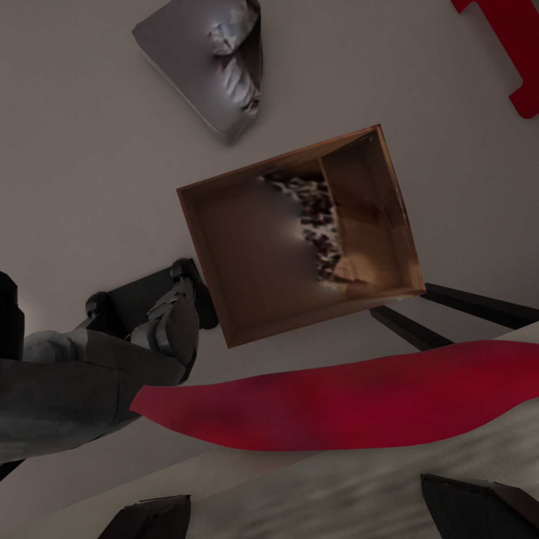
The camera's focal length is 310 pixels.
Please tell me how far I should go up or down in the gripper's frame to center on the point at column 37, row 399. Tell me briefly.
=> It's 1.1 cm down in the gripper's frame.
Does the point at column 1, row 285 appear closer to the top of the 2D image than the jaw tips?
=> Yes.
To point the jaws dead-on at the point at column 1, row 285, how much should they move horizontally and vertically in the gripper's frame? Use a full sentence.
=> The lateral and vertical move bringing the gripper in line with the point at column 1, row 285 is 20.2 cm left and 6.6 cm up.
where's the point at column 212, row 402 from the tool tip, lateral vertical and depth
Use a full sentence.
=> From the current fingertip position, the point at column 212, row 402 is reached by moving 2.9 cm left, 1.8 cm up and 1.4 cm forward.
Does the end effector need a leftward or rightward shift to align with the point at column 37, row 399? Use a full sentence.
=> The point at column 37, row 399 lies to the gripper's left.
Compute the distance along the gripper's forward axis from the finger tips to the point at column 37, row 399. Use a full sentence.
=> The forward distance from the fingertips along the approach axis to the point at column 37, row 399 is 12.0 cm.
